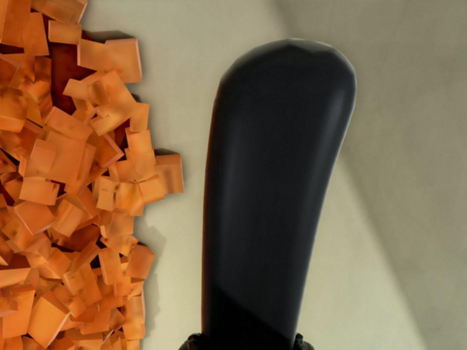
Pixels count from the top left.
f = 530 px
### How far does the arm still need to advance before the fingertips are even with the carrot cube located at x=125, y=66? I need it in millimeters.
45mm

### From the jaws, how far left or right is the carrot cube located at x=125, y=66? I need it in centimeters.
left 3.0cm

